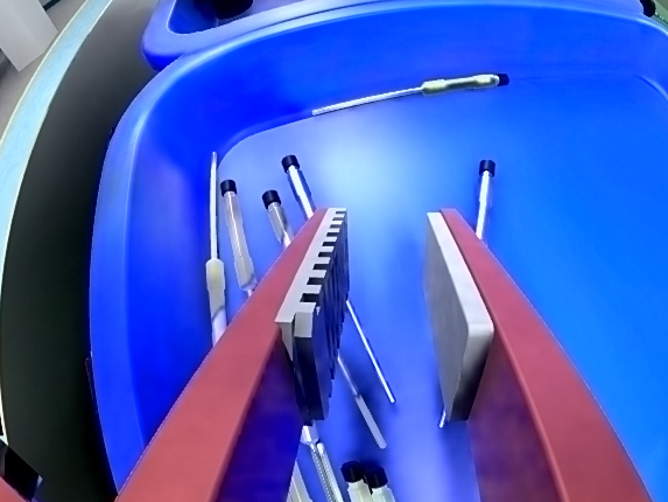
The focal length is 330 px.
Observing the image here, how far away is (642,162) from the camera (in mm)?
98

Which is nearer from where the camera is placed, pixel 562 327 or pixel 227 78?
pixel 562 327

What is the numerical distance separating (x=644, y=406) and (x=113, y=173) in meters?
0.197

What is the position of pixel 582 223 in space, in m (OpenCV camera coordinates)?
(0.091, -0.010, 0.095)

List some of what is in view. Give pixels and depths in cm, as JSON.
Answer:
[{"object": "pin", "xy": [482, 188], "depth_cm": 9.9}]

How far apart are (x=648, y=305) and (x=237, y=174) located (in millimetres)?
168

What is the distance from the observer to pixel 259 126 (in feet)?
0.418

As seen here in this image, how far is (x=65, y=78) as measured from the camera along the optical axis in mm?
191

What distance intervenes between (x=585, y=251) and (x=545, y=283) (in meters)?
0.023

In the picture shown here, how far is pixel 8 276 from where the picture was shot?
0.408 feet

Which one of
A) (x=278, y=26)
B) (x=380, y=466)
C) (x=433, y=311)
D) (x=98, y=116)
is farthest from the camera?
(x=98, y=116)

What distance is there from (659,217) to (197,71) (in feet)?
0.648

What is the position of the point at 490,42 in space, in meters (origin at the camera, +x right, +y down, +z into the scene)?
(0.065, -0.090, 0.109)

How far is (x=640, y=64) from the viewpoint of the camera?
0.110 m

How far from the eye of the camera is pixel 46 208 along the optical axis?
137 mm

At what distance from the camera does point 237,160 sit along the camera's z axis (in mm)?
124

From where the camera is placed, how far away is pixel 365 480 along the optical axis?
0.079 meters
